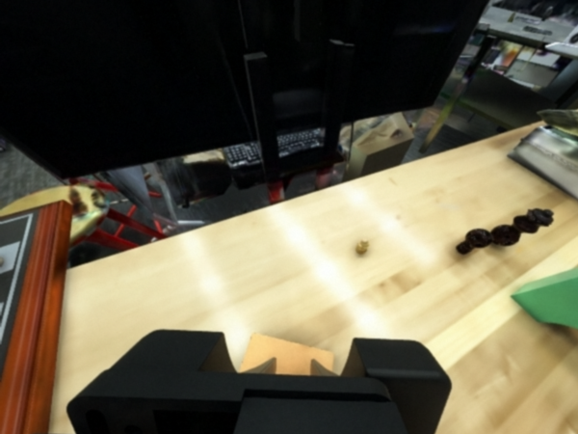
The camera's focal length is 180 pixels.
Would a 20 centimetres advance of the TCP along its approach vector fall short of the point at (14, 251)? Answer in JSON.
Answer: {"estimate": false}
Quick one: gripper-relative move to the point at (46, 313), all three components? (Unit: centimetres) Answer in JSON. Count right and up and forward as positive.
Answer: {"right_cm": -25.3, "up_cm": 0.6, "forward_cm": 5.0}
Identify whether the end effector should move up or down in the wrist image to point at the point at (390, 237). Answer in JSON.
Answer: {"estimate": "up"}
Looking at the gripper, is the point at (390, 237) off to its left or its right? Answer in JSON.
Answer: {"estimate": "right"}
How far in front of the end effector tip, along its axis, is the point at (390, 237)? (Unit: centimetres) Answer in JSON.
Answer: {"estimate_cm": 15.4}
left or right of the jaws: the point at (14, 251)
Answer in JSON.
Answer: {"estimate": "left"}
